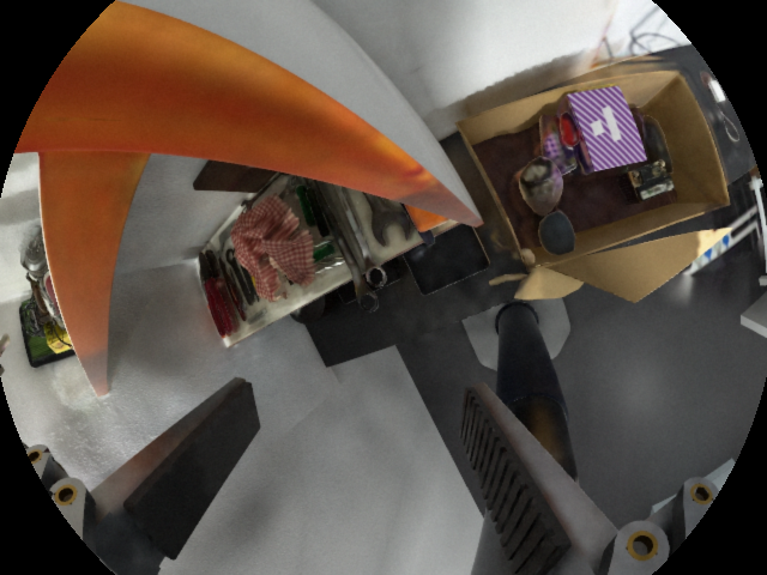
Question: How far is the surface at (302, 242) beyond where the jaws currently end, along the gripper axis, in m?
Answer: 0.356 m

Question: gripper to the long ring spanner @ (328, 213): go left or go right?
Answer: left

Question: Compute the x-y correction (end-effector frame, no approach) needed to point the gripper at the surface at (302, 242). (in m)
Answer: left by 0.127 m, up by 0.074 m

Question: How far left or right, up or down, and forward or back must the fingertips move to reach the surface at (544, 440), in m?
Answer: right by 0.279 m, down by 0.243 m, forward by 0.222 m

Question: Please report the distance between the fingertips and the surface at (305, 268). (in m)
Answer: 0.390 m

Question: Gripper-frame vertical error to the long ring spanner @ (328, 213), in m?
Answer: up by 0.121 m

